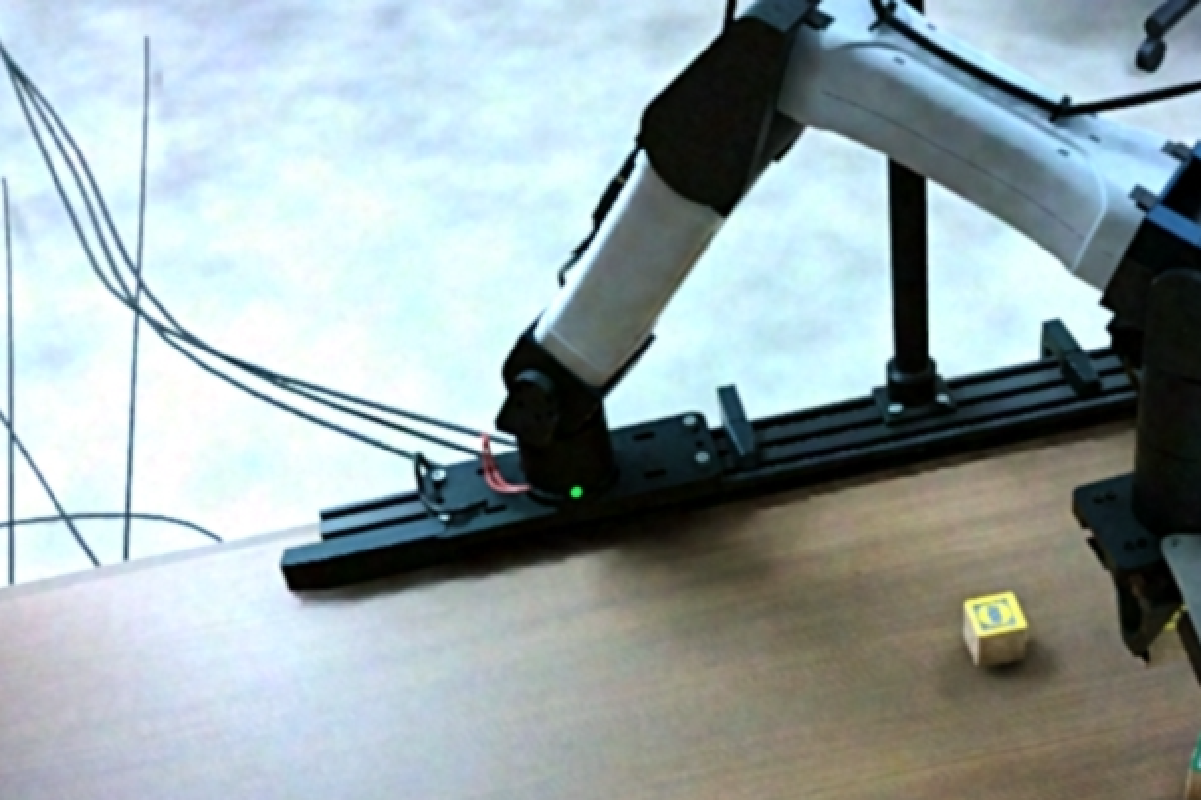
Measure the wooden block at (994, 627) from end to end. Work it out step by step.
Physical size ≈ 4.1 cm
Edge pixels: (988, 597), (1002, 663)
Size in the image = sqrt((1002 - 988)^2 + (663 - 597)^2) = 67 px
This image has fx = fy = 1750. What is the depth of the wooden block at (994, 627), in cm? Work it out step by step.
Distance from the camera = focal length * physical size / size in the image = 1750 * 4.1 / 67 = 107.1 cm
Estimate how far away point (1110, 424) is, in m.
1.221
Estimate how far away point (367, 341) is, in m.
2.569
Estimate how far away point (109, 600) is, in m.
1.184
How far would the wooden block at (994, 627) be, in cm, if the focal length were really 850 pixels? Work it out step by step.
Distance from the camera = focal length * physical size / size in the image = 850 * 4.1 / 67 = 52.0 cm
